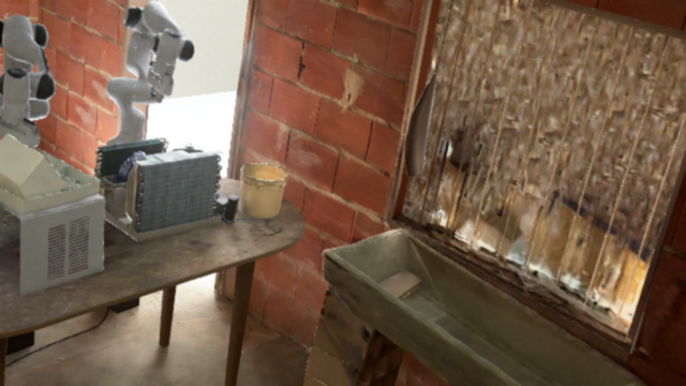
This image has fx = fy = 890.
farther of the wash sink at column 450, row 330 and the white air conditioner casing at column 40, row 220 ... the wash sink
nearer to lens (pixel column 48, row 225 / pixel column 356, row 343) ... pixel column 48, row 225
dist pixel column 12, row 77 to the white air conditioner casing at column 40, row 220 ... 0.52m
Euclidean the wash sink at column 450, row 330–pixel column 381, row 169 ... 0.79m
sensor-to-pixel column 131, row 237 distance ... 3.49m
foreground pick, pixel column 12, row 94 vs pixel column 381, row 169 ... pixel column 12, row 94
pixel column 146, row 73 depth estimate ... 4.11m
